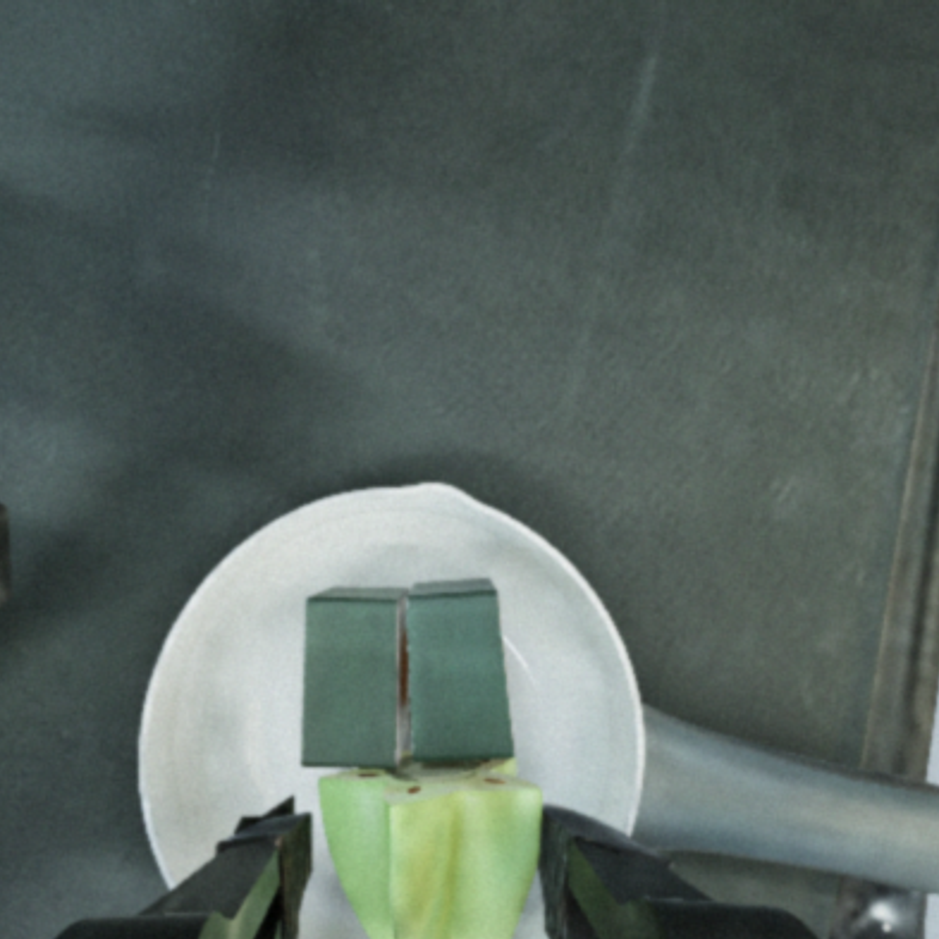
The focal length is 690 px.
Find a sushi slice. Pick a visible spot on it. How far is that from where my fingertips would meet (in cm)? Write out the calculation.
Where the fingertips would meet: at (417, 821), depth ≈ 15.9 cm
Sushi slice: at (359, 689), depth ≈ 15.2 cm
Forward = object depth − fingertip depth = 15.2 − 15.9 = -0.7 cm
Right of the fingertips ≈ -1.3 cm
Down from the fingertips ≈ -3.2 cm
Distance = √(forward² + right² + down²) = √((-0.7)² + (-1.3)² + (-3.2)²) = 3.5 cm
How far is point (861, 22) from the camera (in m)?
0.23
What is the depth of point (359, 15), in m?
0.22
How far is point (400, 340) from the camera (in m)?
0.21
